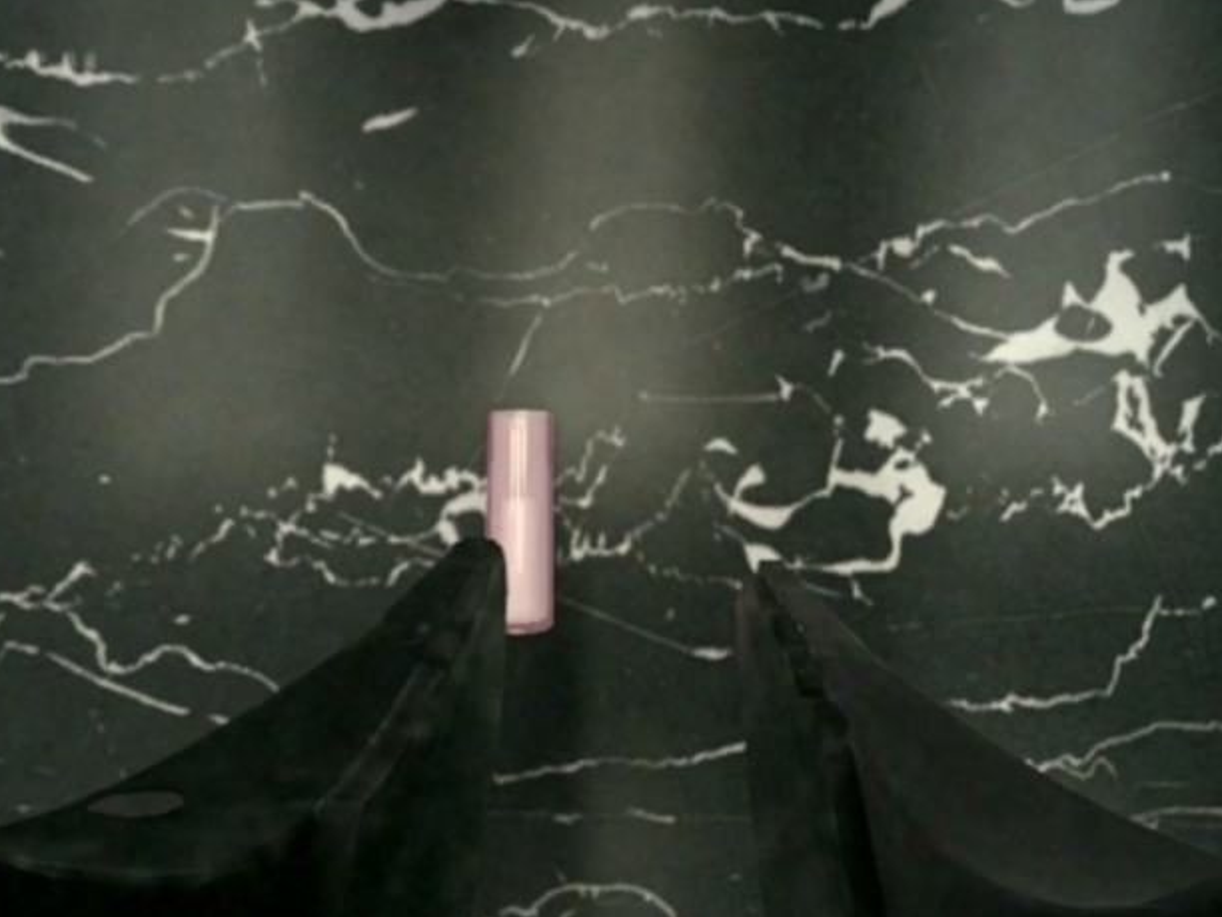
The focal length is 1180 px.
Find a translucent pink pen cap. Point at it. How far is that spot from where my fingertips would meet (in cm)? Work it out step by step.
Where the fingertips would meet: pixel (625, 540), depth ≈ 13.9 cm
Translucent pink pen cap: pixel (528, 470), depth ≈ 20.9 cm
Ahead = object depth - fingertip depth = 20.9 - 13.9 = 7.0 cm
Right of the fingertips ≈ -1.9 cm
Down from the fingertips ≈ -0.2 cm
Distance = sqrt(ahead^2 + right^2 + down^2) = sqrt(7.0^2 + (-1.9)^2 + (-0.2)^2) = 7.3 cm
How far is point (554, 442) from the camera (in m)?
0.22
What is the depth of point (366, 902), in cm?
7.5
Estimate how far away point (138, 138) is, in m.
0.22
